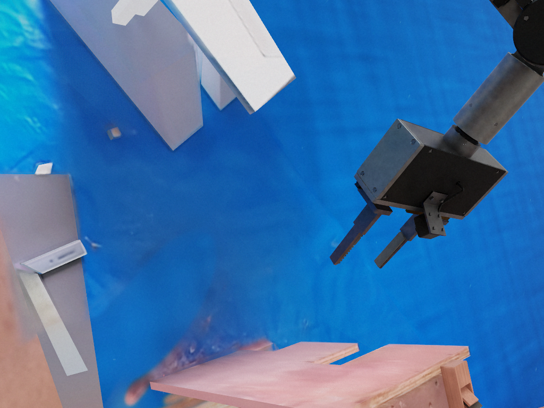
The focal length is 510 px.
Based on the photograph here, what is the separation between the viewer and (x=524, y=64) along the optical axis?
480 millimetres

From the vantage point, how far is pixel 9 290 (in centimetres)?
103.4

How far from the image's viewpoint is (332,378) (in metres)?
0.905

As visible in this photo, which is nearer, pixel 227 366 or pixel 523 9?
pixel 523 9

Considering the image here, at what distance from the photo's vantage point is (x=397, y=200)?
52.9 cm

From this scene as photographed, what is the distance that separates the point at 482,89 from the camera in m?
0.502

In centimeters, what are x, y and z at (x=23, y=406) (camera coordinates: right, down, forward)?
(-49.1, 39.9, 101.0)

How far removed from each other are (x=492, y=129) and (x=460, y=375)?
51.9 centimetres

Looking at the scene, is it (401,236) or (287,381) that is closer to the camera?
(401,236)

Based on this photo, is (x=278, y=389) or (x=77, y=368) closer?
(x=278, y=389)

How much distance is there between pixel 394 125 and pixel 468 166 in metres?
0.097

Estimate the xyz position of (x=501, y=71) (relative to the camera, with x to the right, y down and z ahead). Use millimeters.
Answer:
(218, -125, 486)

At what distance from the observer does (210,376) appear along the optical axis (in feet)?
3.646

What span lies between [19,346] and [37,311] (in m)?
0.073

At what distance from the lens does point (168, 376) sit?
1.191 metres

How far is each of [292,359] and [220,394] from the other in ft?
0.712

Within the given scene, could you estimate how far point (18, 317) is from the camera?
103.5 centimetres

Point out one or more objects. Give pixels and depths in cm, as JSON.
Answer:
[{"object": "carpenter square", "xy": [50, 322], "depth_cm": 106.9}, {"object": "reddish wooden block", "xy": [465, 392], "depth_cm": 86.8}]
